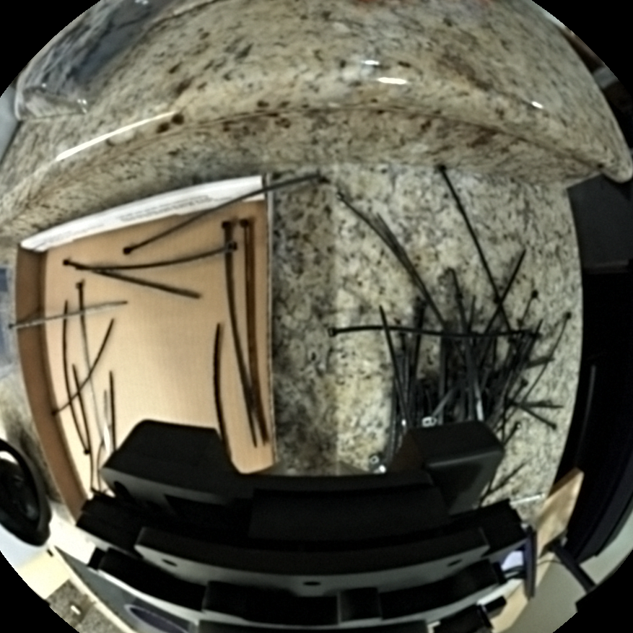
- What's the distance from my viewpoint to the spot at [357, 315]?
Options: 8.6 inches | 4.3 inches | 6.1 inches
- 8.6 inches
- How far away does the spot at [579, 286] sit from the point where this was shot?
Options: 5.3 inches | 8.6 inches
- 8.6 inches
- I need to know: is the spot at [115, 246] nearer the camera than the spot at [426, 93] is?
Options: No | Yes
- No
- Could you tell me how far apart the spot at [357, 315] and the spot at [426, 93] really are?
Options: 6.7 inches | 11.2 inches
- 6.7 inches
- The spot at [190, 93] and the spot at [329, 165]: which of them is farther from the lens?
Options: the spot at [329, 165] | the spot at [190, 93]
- the spot at [329, 165]
